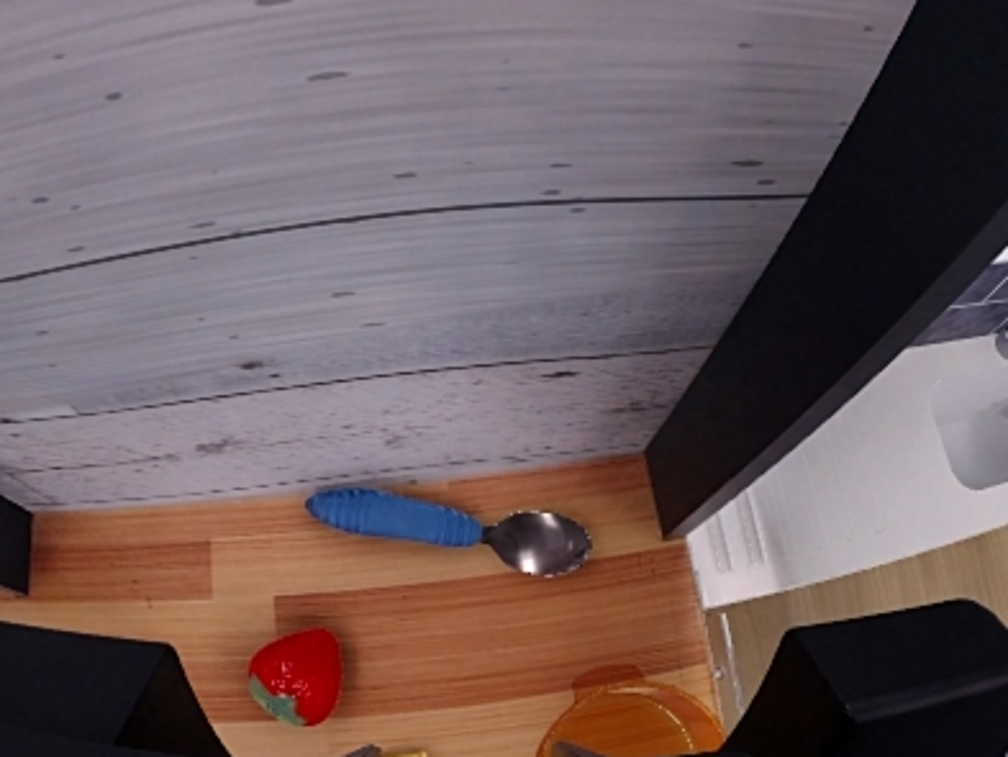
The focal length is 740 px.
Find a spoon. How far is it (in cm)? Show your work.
Position in the image: (378, 517)
Edge pixels: (305, 510), (589, 550)
Span in pixels = sqrt((589 - 305)**2 + (550 - 510)**2) = 287 px
True span ~ 13.6 cm
Depth = focal length * true span / span in pixels = 740 * 13.6 / 287 = 35.1 cm
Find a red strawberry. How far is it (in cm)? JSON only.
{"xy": [293, 696], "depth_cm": 27.6}
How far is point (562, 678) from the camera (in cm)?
31.3
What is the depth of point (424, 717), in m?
0.305
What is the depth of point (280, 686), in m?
0.277
